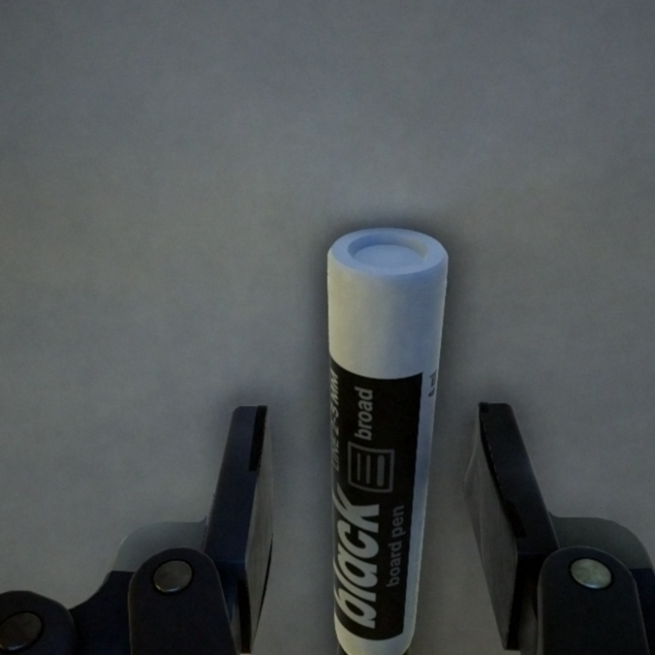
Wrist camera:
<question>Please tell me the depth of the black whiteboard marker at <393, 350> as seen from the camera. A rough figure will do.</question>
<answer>About 11 cm from the camera.</answer>
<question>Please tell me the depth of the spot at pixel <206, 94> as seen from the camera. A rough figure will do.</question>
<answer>About 11 cm from the camera.</answer>
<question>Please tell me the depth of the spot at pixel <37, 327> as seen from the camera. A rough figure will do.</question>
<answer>About 13 cm from the camera.</answer>
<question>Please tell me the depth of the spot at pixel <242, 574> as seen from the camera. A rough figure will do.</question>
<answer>About 10 cm from the camera.</answer>
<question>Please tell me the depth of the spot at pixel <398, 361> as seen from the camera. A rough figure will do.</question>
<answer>About 11 cm from the camera.</answer>
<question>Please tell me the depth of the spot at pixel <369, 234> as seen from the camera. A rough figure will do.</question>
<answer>About 12 cm from the camera.</answer>
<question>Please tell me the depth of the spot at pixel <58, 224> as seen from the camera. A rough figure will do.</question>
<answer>It's roughly 12 cm from the lens.</answer>
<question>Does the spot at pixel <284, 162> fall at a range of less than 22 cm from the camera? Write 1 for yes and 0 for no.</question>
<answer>1</answer>
